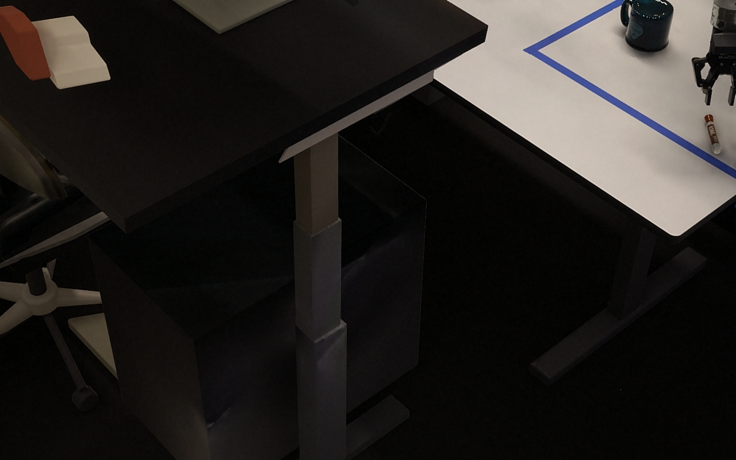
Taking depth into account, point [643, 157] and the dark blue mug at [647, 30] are 0.4 m apart.
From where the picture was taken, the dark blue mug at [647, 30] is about 2.8 m away.
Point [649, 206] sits 2.4 m from the camera.
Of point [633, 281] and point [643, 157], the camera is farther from point [633, 281].
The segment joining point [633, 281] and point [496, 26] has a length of 0.8 m.
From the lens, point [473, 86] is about 2.7 m away.
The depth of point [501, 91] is 2.7 m.
